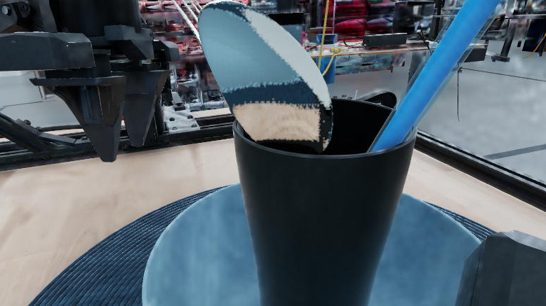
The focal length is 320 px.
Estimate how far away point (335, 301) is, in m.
0.143
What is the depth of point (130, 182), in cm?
39.2
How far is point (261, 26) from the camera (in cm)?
8.0
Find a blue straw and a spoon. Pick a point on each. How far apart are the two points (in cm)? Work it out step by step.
Blue straw: pixel (416, 98), depth ≈ 10.1 cm
Spoon: pixel (299, 94), depth ≈ 10.2 cm
Offset in the image plane ≈ 3.7 cm
Depth offset = 10.2 − 10.1 = 0.1 cm
Total distance = √(offset in the image plane² + depth offset²) = √(3.7² + 0.1²) = 3.7 cm
